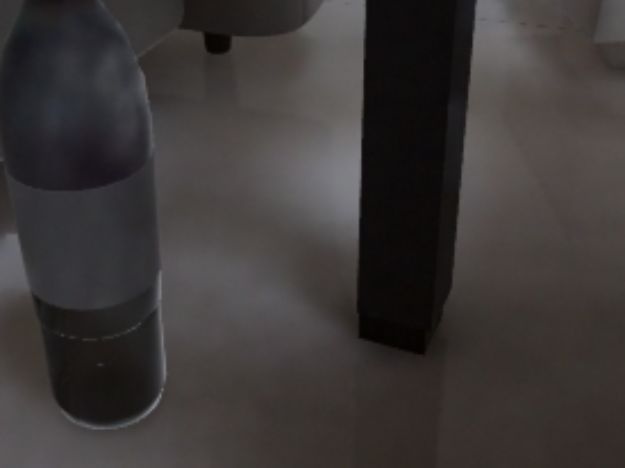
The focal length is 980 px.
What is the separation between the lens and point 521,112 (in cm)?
81.0

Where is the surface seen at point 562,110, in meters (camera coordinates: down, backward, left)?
(-0.101, -0.813, -0.198)

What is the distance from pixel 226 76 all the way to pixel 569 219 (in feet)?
1.111

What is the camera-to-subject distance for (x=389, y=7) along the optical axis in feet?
1.499

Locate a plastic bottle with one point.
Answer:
[112,294]

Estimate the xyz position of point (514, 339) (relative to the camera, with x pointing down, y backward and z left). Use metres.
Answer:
(0.058, -0.575, -0.111)

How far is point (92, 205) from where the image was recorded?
42.1 cm

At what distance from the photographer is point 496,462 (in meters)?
0.499

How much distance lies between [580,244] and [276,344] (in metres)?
0.217

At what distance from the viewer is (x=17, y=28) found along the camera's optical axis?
0.396 meters

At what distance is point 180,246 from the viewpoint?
0.647 meters

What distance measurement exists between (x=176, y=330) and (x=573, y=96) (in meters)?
0.427

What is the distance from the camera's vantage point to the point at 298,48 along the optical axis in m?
0.922

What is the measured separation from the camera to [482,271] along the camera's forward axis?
2.063ft
